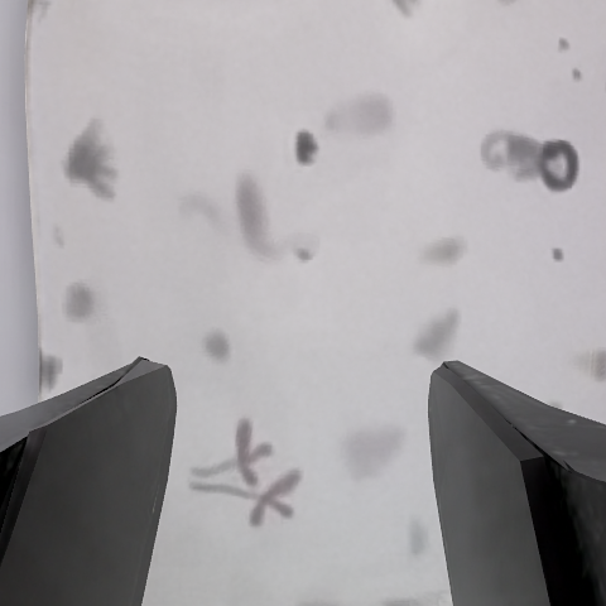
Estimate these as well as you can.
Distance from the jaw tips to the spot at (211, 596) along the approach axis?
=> 2.7 cm.
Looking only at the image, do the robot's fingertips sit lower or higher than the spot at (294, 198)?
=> Lower.
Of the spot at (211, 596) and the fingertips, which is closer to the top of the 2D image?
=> The fingertips.
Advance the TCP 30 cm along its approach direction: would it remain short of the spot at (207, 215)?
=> Nope.
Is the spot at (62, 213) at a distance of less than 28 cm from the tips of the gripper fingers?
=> Yep.
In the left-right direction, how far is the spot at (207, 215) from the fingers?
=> 3.2 cm left.
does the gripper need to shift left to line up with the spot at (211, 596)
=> Yep.
